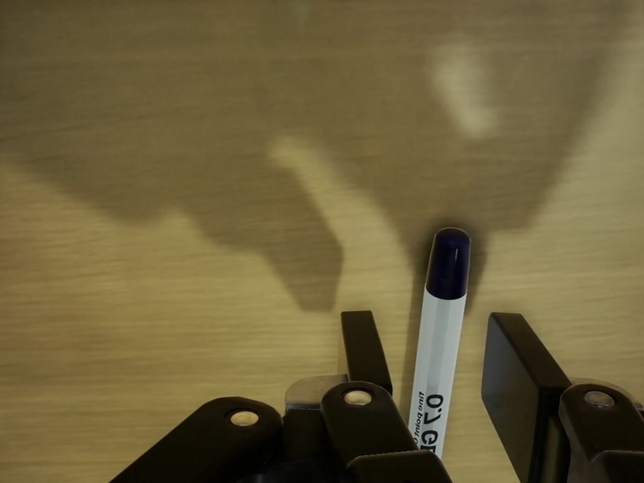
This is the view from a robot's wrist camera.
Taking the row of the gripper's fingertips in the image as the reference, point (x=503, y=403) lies below it.
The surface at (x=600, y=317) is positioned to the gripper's right.
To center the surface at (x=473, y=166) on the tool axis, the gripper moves 1.0 cm right and 4.0 cm up.
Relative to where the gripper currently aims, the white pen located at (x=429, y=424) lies 0.4 cm right and 2.8 cm down.
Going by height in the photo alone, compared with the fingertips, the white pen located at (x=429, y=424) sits lower.
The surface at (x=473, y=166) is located 4.2 cm from the end effector's fingertips.
